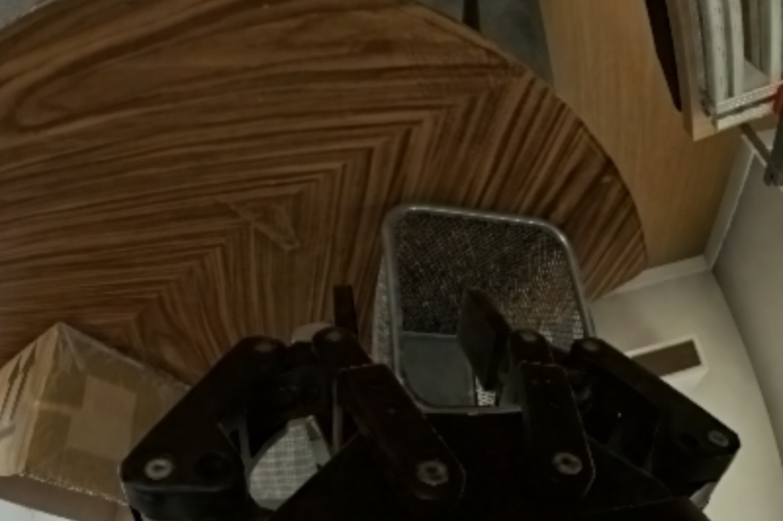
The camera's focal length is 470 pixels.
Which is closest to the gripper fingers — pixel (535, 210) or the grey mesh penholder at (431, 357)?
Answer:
pixel (535, 210)
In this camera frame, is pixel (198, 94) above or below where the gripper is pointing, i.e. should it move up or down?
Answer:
up
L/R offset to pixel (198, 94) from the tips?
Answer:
left 0.077 metres
